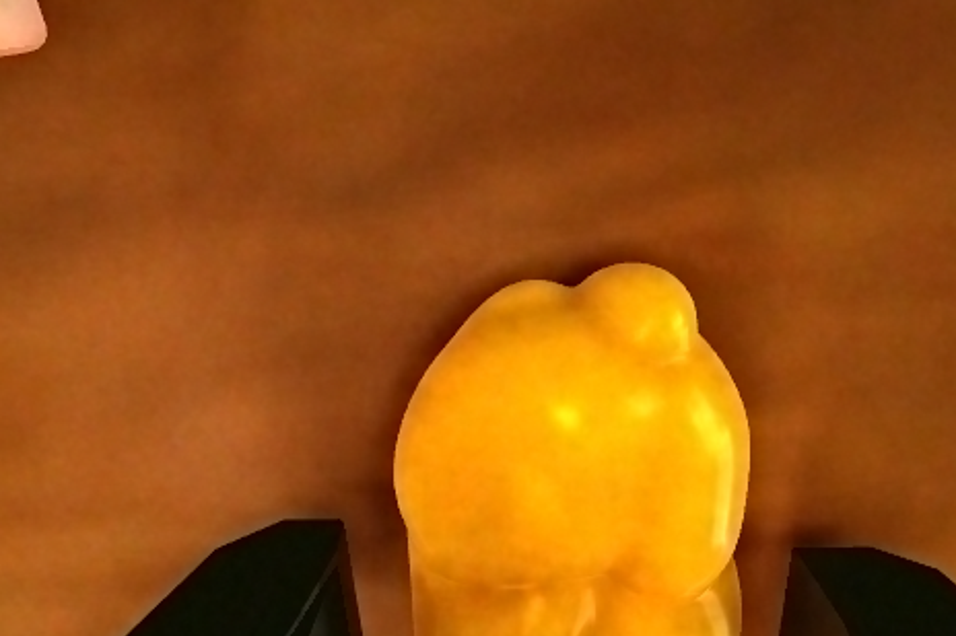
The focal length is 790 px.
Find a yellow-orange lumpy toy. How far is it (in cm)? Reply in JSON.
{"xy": [530, 418], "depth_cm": 6.4}
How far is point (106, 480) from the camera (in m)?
0.096
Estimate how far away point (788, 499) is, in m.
0.097
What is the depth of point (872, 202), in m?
0.081
